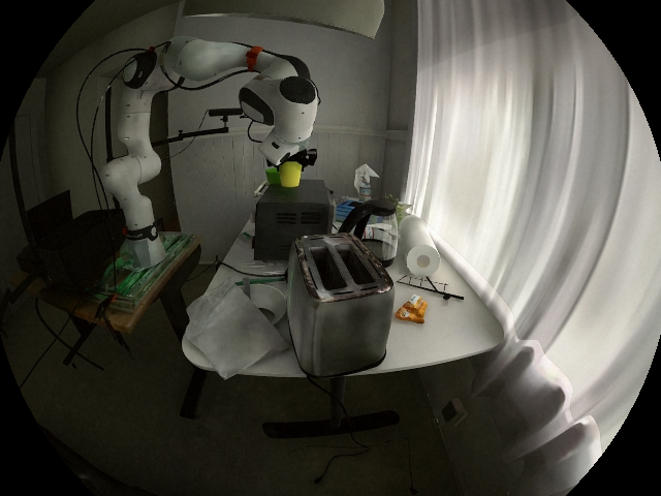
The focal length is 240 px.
<question>Compute the depth of the yellow cup seen at [289, 173] in camera coordinates. I need it in inches. Roughly is fine. Leave out the unit.</question>
<answer>26</answer>
<question>From where this photo was taken, how far away is the spot at [402, 226] in inches? Roughly is fine. Leave out the unit.</question>
<answer>34</answer>
<question>Is the orange bag seen at [414, 312] nearer to the camera than the white sheet seen at [234, 337], or the other way round?</question>
<answer>white sheet</answer>
<question>For the paper towel roll seen at [417, 252] and the silver toaster seen at [322, 329], how much farther from the camera is the first in inches? Roughly is fine. Leave out the unit.</question>
<answer>14</answer>
<question>How far into the scene is the spot at [88, 249], counting from the camera in inches? Roughly is fine. Leave out the unit.</question>
<answer>23</answer>
